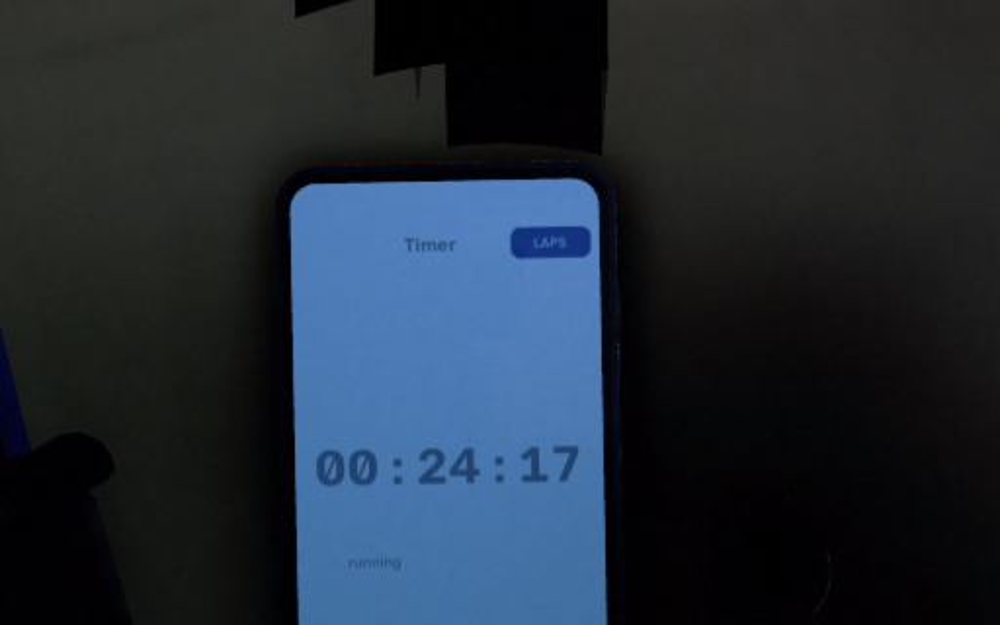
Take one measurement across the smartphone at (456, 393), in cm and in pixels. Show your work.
Actual size ≈ 7.8 cm
Endpoints: (279, 397), (618, 391)
Size in pixels = sqrt((618 - 279)^2 + (397 - 391)^2) = 339 px
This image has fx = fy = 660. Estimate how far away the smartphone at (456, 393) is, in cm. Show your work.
Depth = focal length * actual size / size in pixels = 660 * 7.8 / 339 = 15.2 cm
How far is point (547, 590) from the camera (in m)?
0.152
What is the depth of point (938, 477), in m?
0.161
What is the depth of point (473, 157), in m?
0.162
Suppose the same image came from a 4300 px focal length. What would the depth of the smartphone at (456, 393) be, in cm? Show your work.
Depth = focal length * actual size / size in pixels = 4300 * 7.8 / 339 = 98.9 cm
